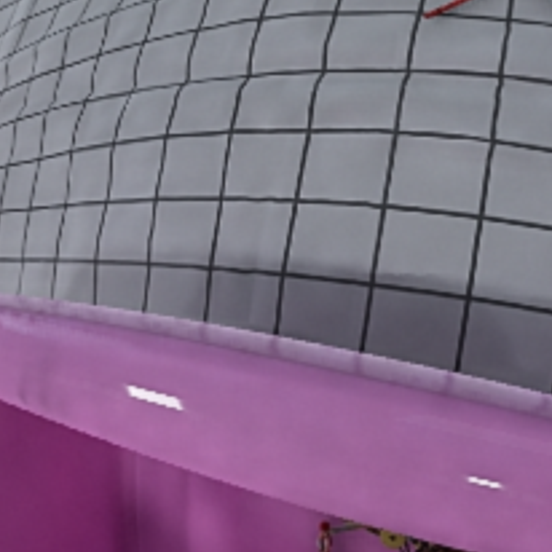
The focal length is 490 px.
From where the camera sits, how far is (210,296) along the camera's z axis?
0.28m

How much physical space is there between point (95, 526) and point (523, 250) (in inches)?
11.26

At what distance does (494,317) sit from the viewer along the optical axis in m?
0.21

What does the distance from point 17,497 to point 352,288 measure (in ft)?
0.68

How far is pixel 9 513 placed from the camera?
0.22 meters

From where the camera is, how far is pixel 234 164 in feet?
0.90

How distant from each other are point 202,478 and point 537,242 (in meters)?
0.21

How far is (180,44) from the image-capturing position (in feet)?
0.99

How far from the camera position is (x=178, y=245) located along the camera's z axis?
28.7 centimetres

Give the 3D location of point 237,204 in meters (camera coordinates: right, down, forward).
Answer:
(-0.022, -0.039, 0.271)

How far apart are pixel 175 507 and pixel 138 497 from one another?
0.102ft

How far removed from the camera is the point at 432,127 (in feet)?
0.74

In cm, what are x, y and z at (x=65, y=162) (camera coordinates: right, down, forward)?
(-15.7, -8.9, 34.3)

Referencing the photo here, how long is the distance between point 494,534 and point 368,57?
25.5 cm

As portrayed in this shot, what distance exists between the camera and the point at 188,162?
0.29 metres

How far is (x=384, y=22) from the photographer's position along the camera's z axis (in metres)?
0.24

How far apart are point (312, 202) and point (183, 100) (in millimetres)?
114

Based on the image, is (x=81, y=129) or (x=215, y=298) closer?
(x=215, y=298)

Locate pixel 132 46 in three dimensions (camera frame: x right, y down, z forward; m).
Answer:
(-0.110, -0.165, 0.326)

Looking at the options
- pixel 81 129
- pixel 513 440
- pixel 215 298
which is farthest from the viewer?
pixel 81 129

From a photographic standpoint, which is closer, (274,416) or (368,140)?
(274,416)

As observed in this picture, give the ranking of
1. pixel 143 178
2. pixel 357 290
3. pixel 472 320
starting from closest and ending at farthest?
1. pixel 472 320
2. pixel 357 290
3. pixel 143 178

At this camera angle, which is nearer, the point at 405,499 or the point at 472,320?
the point at 405,499
